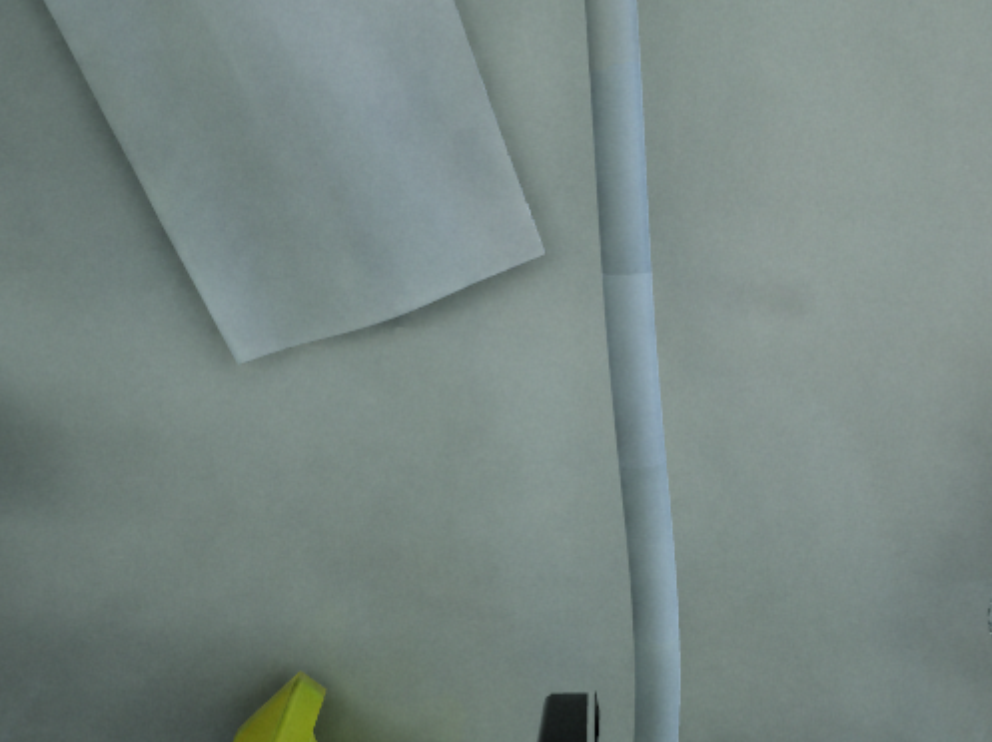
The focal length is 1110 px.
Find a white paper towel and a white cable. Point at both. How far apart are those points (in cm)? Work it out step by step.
White paper towel: at (342, 172), depth: about 25.3 cm
White cable: at (625, 338), depth: about 19.7 cm
Difference in the image plane: about 7.4 cm
Depth difference = 25.3 - 19.7 = 5.6 cm
Straight-line distance = sqrt(difference in the image plane^2 + depth difference^2) = sqrt(7.4^2 + 5.6^2) = 9.3 cm
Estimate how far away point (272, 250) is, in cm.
26.5
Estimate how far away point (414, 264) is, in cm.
26.2
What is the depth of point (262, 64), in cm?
24.4
